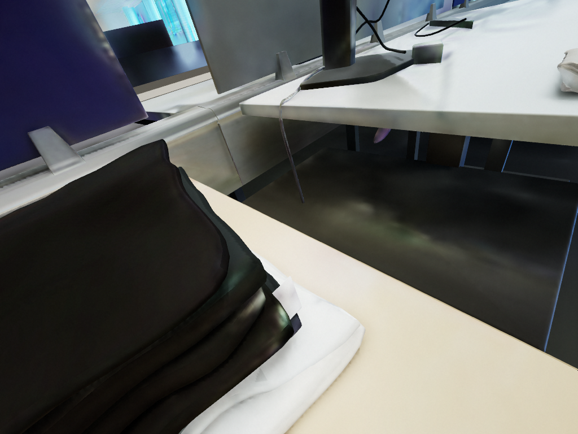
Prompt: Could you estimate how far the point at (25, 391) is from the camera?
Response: 2.7 inches

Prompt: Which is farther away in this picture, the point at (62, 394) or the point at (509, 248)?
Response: the point at (509, 248)

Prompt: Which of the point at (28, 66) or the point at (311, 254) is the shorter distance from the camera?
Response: the point at (311, 254)

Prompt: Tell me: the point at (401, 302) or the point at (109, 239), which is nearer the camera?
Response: the point at (109, 239)

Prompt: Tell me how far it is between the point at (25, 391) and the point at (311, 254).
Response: 7.4 inches

